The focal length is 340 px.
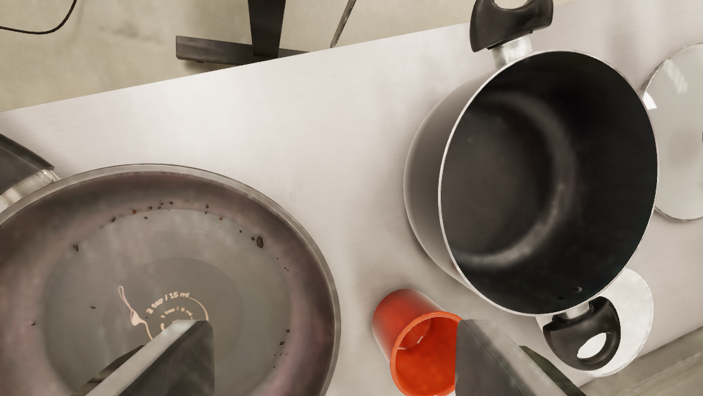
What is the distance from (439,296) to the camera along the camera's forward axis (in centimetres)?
41.4

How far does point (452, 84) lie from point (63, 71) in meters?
1.232

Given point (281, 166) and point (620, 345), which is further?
point (620, 345)

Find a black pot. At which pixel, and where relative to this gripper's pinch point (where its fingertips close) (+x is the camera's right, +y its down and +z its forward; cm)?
[527,164], offset (22.3, -7.8, 34.0)

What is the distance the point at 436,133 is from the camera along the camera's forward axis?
0.301m

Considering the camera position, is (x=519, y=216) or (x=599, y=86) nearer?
(x=599, y=86)

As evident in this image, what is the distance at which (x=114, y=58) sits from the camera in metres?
1.075

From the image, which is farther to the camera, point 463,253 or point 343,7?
point 343,7

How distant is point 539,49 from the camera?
40.9 cm

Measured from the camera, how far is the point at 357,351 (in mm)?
395

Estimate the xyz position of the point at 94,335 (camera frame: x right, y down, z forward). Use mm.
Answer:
(-242, 130, 319)

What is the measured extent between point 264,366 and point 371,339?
0.123 metres

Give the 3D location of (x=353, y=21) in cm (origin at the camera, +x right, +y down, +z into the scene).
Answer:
(0.9, -64.9, 124.6)

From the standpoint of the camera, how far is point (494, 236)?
42.1 centimetres

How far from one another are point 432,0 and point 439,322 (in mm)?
1309

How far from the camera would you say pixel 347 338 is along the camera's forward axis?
1.281 feet

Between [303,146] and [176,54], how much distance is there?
93.1 centimetres

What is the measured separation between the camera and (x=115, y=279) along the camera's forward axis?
0.317m
